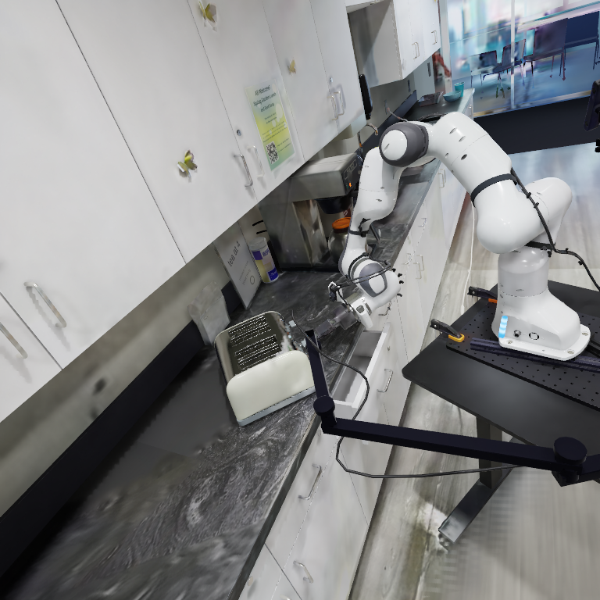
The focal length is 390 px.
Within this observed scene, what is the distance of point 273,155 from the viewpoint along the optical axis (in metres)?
1.41

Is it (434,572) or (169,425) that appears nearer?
(169,425)

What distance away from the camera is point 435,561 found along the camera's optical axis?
1458 millimetres

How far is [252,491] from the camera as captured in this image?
95.7 centimetres

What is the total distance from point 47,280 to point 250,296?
3.306ft

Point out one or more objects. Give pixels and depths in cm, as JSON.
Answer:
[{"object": "toaster", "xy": [262, 352], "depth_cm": 112.0}, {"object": "wipes canister", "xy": [267, 277], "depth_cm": 180.2}]

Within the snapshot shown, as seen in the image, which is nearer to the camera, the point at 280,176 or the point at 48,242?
the point at 48,242

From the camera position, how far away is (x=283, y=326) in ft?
3.98

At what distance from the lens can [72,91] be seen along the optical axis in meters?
0.79

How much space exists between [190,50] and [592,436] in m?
1.34

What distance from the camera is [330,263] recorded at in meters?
1.77

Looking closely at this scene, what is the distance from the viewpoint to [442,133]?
0.92 meters

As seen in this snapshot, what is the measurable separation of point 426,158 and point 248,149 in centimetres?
58.4

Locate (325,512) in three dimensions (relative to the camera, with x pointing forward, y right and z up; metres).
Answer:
(1.207, 0.078, -0.653)

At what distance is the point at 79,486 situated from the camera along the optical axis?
1122 mm

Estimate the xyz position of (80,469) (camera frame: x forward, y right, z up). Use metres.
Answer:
(1.123, -0.627, -0.482)

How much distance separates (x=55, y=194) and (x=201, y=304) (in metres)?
0.75

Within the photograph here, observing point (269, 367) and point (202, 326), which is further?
point (202, 326)
